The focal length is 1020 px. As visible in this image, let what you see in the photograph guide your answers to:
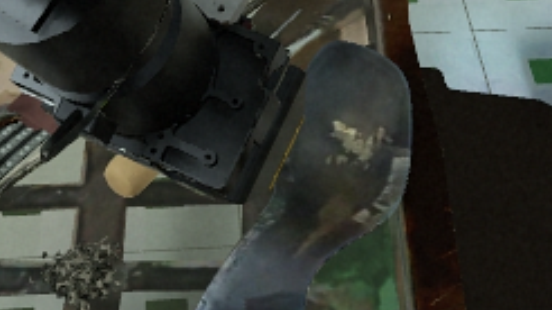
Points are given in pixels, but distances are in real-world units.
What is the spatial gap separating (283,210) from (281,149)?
11.3cm

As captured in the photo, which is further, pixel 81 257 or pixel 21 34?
pixel 81 257

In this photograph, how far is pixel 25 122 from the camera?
572 mm

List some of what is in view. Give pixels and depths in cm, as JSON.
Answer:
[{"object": "translucent shoe sole", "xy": [366, 140], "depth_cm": 57.3}]

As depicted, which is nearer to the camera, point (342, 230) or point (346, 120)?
point (342, 230)

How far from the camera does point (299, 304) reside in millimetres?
488

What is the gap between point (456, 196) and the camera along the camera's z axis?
0.810m

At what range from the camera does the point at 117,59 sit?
308 mm

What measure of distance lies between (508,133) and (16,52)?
625 mm

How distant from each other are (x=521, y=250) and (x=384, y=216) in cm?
27.6

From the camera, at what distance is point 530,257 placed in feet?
2.537

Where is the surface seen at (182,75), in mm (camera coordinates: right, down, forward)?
(-32, -27, 350)

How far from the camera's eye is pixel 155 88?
1.117 ft

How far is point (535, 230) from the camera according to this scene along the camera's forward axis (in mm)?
790

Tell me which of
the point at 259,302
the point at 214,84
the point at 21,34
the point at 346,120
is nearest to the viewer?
the point at 21,34

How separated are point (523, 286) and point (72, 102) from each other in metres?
0.499

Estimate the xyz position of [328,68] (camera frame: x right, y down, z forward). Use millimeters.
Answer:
(31, -50, 593)

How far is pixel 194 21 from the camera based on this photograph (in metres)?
0.351
